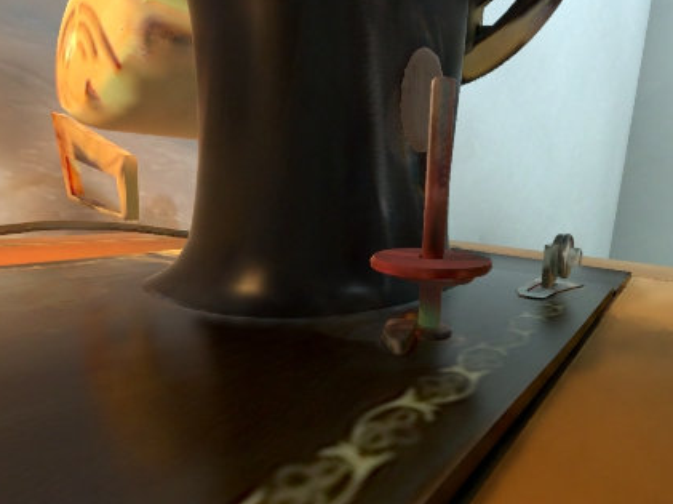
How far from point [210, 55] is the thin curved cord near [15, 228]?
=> 15.7 cm
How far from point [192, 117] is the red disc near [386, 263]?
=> 12.7 cm
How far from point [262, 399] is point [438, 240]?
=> 4.4 cm
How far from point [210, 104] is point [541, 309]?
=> 11.2 cm
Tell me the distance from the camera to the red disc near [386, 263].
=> 7.3 cm
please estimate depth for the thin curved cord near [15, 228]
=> 21.2 cm
